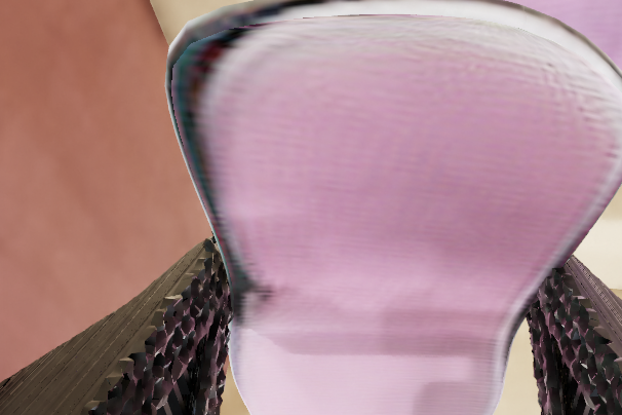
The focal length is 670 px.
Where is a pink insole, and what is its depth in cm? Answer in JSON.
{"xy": [345, 269], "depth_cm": 12.6}
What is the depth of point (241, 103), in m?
0.081
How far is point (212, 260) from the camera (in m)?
0.127
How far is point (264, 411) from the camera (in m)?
0.211
